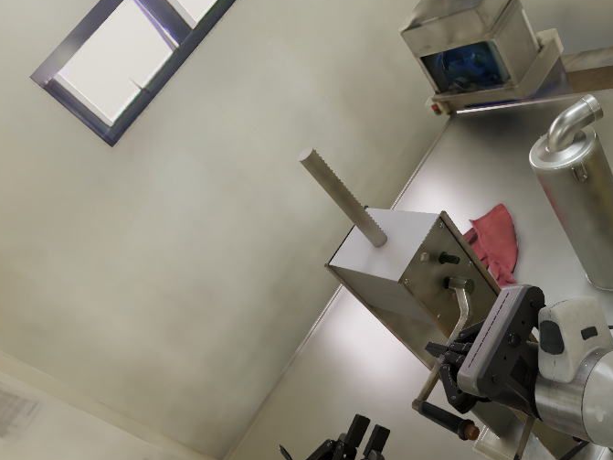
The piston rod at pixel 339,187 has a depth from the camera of 0.7 meters.
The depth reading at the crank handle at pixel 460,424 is 0.5 meters.
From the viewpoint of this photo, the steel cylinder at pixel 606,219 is 1.1 meters away.
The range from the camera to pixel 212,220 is 2.4 meters.
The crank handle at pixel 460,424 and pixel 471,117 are 1.8 meters apart.
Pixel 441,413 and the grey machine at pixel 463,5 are 1.7 meters apart.
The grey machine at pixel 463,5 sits 1.9 meters from the camera.
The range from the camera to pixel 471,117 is 2.1 meters.
